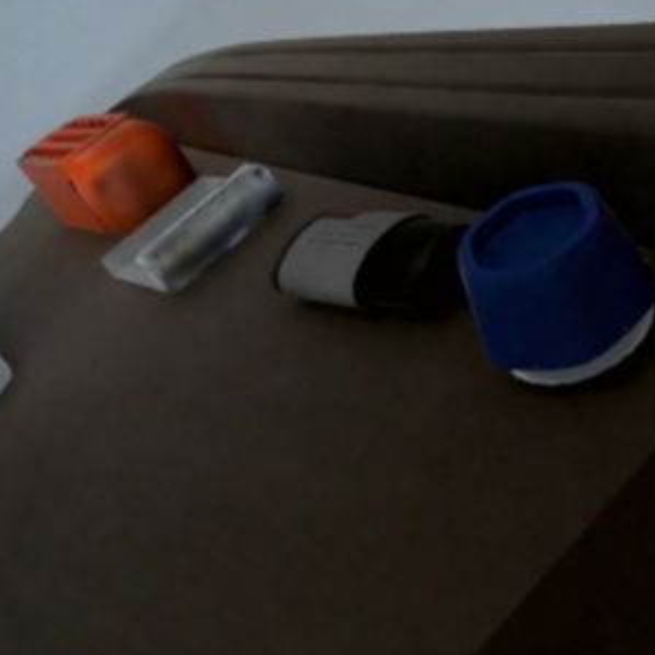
1. Looking at the blue cap at (539, 325), how wide is it, in cm? Round it.
3
2. Tell me the distance from the viewpoint to the blue cap at (539, 325). Use cm. Round it.
14
